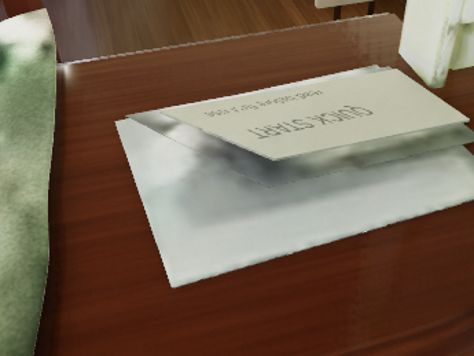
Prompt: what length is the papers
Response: about 18.6 centimeters

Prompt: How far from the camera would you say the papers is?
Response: about 32.7 centimeters

